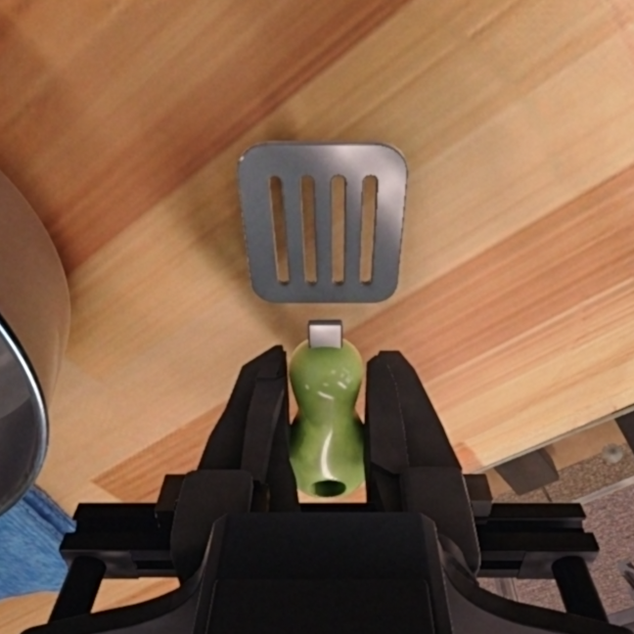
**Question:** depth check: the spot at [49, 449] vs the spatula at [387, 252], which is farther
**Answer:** the spot at [49, 449]

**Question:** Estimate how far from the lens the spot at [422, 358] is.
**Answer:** 164 millimetres

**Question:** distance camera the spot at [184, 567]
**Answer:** 98 millimetres

